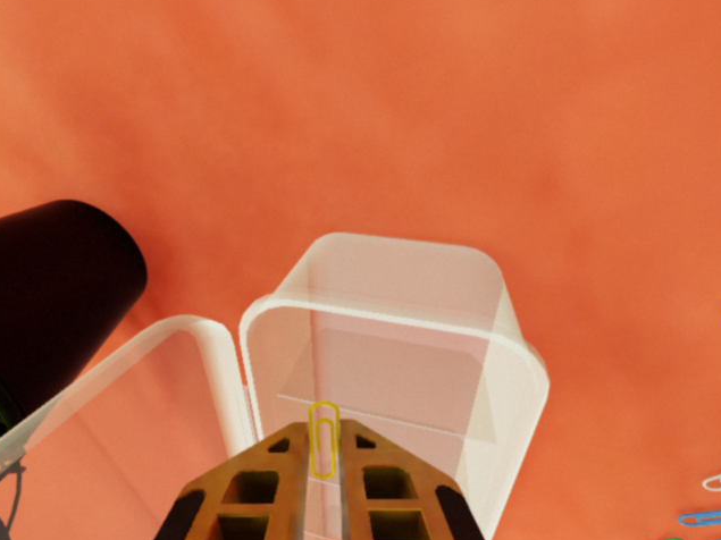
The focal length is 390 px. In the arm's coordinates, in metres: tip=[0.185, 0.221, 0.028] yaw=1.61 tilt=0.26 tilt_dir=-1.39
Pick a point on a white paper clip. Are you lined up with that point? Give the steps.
White paper clip: at (705, 481)
Going straight down, the gripper lands at: (365, 300)
Gap right in the image ≈ 0.153 m
Gap up in the image ≈ -0.070 m
Image right, in the arm's axes = (cos(yaw), sin(yaw)) = (cos(1.61), sin(1.61)) = (-0.039, 0.999)
Image up, in the arm's axes = (-sin(yaw), cos(yaw)) = (-0.999, -0.039)
Move = gap right * image right + gap up * image up = 0.153 * (-0.039, 0.999) + (-0.070) * (-0.999, -0.039) = (0.064, 0.156) m
Goal = tip + move = (0.185, 0.221) + (0.064, 0.156) = (0.249, 0.377) m
Length of the move = sqrt(0.064^2 + 0.156^2) = 0.169 m
Lined up (within 0.02 m)? 0.169 >= 0.02, so no
